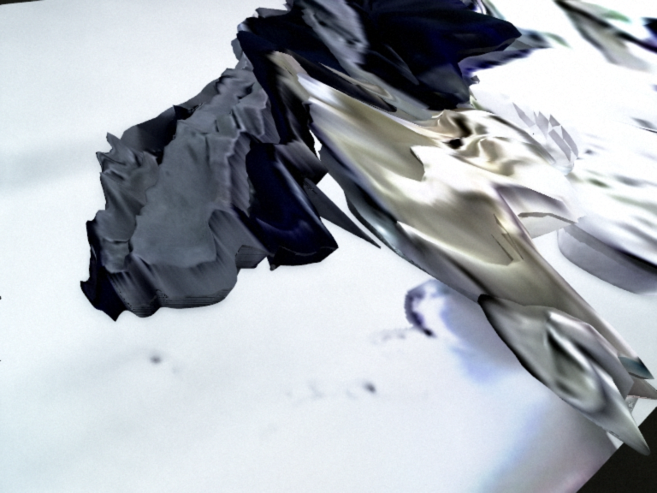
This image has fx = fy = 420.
1. In this picture, how far from the camera is the point at (517, 357)? Tell me briefly.
Close to 25.8 in.
2. Which object, the point at (530, 141) or the point at (613, 359), has more distance to the camera? Answer in a sentence.
My answer is the point at (530, 141).
3. Which is farther away in this picture, the cream garment at (441, 179) or the point at (577, 26)? Tell me briefly.
The point at (577, 26), by depth.
4. Depth reading at the point at (565, 16)? Answer in a sentence.
The point at (565, 16) sits about 44.6 in away.
